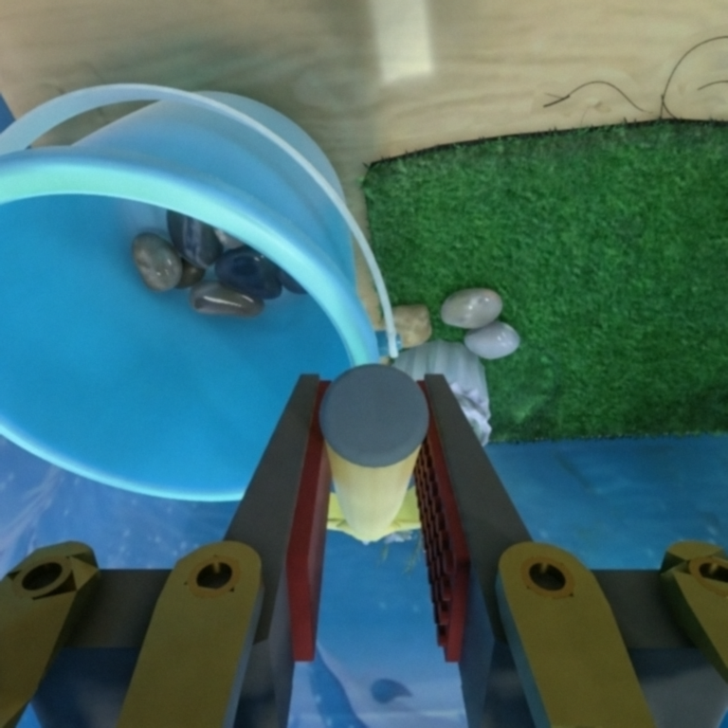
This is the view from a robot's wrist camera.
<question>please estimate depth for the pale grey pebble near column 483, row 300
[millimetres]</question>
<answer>385</answer>
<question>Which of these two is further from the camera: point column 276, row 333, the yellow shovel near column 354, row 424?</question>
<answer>point column 276, row 333</answer>
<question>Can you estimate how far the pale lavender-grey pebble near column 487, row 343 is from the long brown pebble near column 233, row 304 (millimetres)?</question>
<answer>213</answer>
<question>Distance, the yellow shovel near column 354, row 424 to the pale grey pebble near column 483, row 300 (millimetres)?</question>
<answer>319</answer>
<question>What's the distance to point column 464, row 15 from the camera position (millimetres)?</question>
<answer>277</answer>
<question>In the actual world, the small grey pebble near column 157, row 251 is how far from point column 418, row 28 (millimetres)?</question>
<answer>226</answer>
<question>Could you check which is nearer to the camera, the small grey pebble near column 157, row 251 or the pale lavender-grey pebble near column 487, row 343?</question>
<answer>small grey pebble</answer>
